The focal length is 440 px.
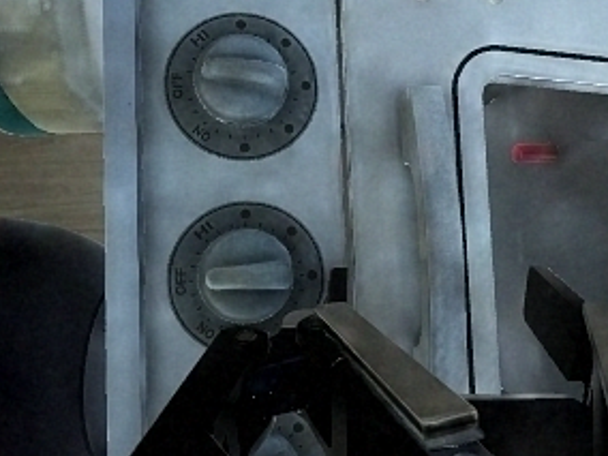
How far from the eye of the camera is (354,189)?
0.571 ft

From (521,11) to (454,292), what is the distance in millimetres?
125

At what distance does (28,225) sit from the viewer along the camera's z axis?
0.24 metres

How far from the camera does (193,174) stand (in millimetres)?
175

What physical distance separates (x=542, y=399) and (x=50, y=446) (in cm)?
19.3

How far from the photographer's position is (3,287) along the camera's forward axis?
0.661 ft

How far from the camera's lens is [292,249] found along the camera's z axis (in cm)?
17.4

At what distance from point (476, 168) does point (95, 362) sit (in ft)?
0.64

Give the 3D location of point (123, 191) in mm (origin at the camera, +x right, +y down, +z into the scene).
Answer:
(-63, -14, 170)

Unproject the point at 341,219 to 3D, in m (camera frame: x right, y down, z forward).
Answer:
(0.017, -0.004, 0.175)

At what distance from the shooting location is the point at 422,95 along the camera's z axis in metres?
0.16

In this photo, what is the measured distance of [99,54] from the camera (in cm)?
23.4

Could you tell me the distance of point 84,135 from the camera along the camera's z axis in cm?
150.9

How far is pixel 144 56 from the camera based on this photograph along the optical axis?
17.7 centimetres

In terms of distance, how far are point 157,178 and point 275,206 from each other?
4.5cm

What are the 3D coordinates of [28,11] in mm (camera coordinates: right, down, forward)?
(-117, -95, 205)

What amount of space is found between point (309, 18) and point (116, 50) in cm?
7.4
